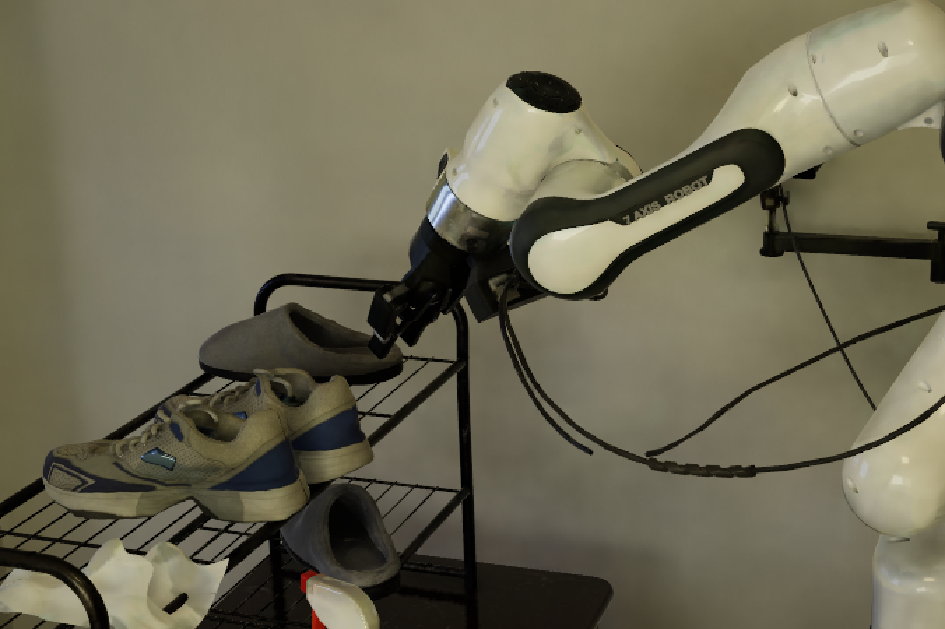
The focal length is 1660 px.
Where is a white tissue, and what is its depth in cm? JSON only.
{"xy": [160, 577], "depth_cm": 150.0}
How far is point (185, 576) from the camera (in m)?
1.504
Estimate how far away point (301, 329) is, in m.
2.073
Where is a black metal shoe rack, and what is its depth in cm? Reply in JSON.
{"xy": [469, 508], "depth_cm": 214.7}
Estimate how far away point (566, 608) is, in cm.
212.2
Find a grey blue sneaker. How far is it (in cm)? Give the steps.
Location: (245, 454)
Edges: (46, 456), (294, 462)
Size in the image = √((294 − 46)² + (462 − 456)²) = 248 px
Physical size ≈ 26.2 cm
Depth = focal length × physical size ÷ size in the image = 1660 × 26.2 ÷ 248 = 175.4 cm
